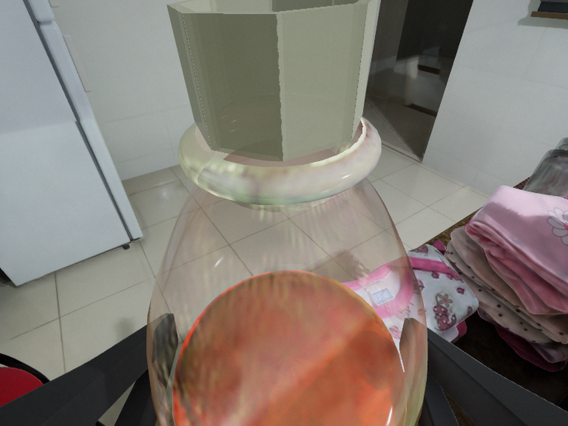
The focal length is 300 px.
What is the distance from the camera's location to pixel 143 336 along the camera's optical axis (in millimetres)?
85

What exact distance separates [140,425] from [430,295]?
1.065ft

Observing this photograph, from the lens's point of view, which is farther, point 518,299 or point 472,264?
point 472,264

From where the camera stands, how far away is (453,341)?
0.385 meters

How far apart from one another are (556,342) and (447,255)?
15.2 centimetres

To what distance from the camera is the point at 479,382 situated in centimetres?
6.5

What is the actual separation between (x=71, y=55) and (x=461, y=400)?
1.632 m

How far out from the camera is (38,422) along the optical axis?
5.2cm

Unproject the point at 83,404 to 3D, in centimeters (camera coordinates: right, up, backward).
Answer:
(-4.1, -3.9, -6.1)

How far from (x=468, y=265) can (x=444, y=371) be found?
1.308 ft

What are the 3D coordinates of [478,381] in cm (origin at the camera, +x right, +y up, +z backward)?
(4.2, -3.7, -6.5)

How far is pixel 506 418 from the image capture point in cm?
5.7

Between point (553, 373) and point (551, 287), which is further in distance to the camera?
point (553, 373)

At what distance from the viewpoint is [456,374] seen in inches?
2.84

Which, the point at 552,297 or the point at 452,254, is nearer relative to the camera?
the point at 552,297

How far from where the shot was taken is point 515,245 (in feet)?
1.119

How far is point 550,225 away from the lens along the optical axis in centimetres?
35.2
